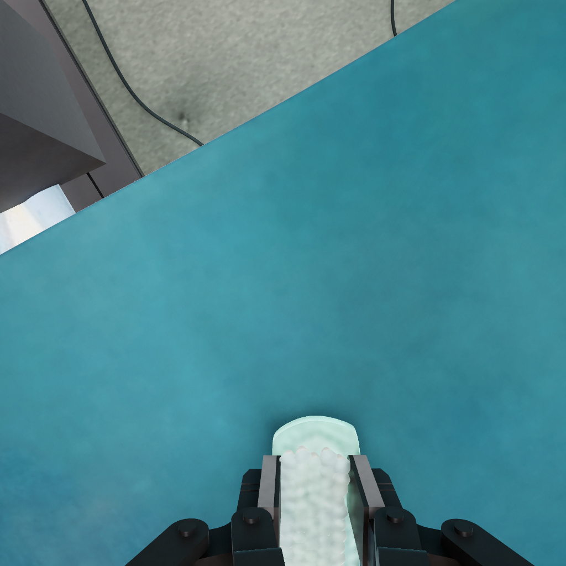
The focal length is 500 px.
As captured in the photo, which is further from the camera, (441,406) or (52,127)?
(52,127)

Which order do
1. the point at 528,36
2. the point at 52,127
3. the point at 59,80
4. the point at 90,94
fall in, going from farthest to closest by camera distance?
the point at 90,94 > the point at 59,80 > the point at 52,127 > the point at 528,36

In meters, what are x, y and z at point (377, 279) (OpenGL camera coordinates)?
(0.040, 0.002, -0.212)

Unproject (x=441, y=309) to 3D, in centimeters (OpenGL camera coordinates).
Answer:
(6.8, -1.1, -21.3)

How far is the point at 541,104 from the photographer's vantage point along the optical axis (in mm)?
207

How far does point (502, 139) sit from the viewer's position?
20.8cm

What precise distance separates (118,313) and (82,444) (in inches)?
2.33

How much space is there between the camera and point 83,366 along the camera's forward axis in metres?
0.214

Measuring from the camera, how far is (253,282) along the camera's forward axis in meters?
0.212

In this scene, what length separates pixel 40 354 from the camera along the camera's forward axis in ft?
0.700

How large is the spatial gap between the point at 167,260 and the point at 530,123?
0.161 meters

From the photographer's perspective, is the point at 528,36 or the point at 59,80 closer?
the point at 528,36

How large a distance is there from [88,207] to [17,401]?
0.290 ft

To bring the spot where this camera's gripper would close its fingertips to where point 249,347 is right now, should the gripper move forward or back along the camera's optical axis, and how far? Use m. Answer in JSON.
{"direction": "forward", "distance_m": 0.027}

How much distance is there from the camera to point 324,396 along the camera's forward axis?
0.215 metres

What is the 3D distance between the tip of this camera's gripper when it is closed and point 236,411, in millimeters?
48

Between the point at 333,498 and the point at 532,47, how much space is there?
7.71 inches

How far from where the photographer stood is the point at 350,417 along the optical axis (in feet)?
0.709

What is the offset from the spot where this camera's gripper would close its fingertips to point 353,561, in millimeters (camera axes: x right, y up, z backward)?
(16, -34, -11)

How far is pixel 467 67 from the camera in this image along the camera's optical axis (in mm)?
206

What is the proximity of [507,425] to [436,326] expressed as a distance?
0.176 ft

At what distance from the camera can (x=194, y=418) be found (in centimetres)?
21.6

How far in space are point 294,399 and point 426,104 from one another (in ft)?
0.445

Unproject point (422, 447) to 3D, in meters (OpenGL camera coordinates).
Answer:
(0.060, -0.071, -0.217)

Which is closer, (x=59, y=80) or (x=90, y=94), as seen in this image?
(x=59, y=80)

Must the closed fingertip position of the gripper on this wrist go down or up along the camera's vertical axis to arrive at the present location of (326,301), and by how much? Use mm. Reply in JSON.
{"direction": "up", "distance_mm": 68}

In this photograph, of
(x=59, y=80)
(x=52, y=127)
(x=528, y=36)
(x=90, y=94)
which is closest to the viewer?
(x=528, y=36)
